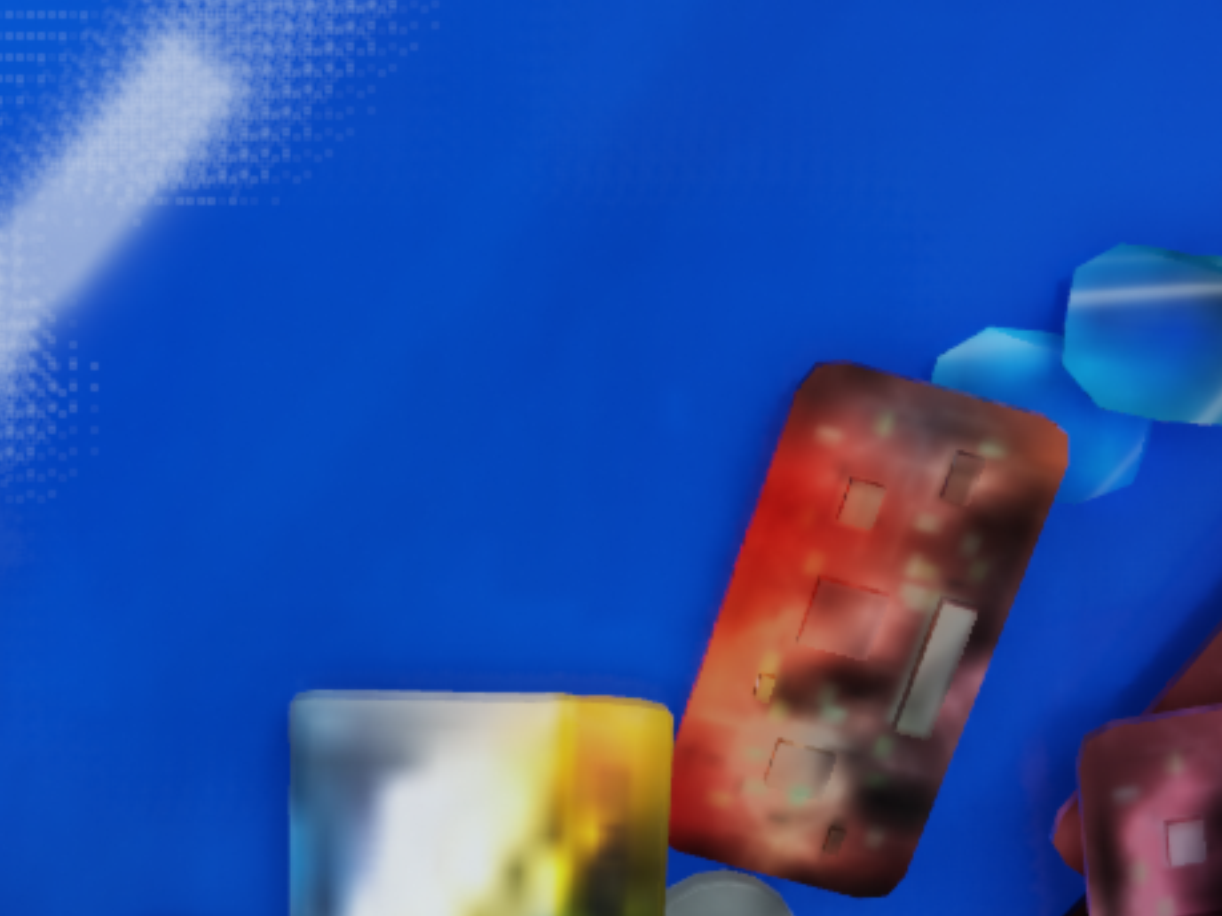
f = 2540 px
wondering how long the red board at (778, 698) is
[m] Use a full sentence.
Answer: The length of the red board at (778, 698) is about 0.033m.
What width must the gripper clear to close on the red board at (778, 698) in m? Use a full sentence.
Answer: To grasp the red board at (778, 698), the gripper must open about 0.017m.
